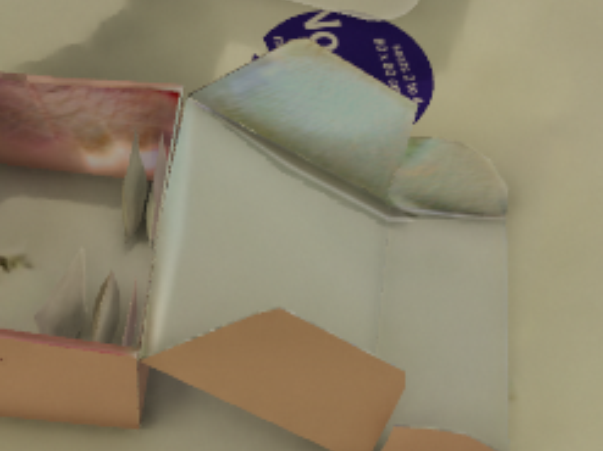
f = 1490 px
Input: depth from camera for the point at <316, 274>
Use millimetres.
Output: Roughly 845 millimetres.
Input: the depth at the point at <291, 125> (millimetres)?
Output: Roughly 864 millimetres.
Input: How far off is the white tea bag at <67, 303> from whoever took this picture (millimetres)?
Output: Roughly 802 millimetres.
